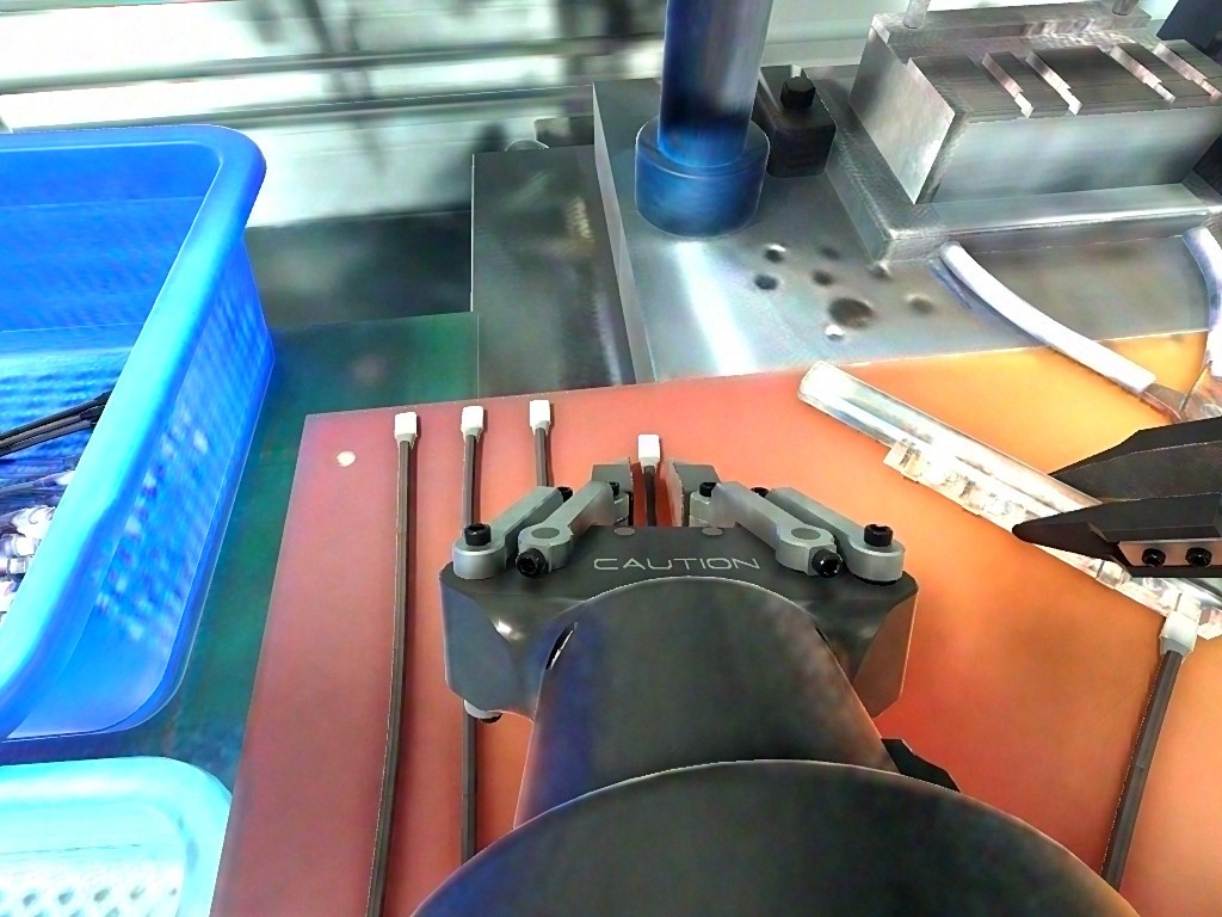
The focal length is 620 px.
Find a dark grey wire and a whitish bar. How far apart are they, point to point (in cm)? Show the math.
Dark grey wire: pixel (394, 724), depth: about 18.2 cm
Whitish bar: pixel (942, 456), depth: about 22.7 cm
Gap in the image plane: about 20.2 cm
Depth gap = 22.7 - 18.2 = 4.5 cm
Straight-line distance = sqrt(gap in the image plane^2 + depth gap^2) = sqrt(20.2^2 + 4.5^2) = 20.7 cm
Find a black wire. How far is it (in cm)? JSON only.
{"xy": [1124, 819], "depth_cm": 16.5}
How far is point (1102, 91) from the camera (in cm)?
28.4
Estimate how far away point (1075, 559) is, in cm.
21.1
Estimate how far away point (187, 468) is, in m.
0.305
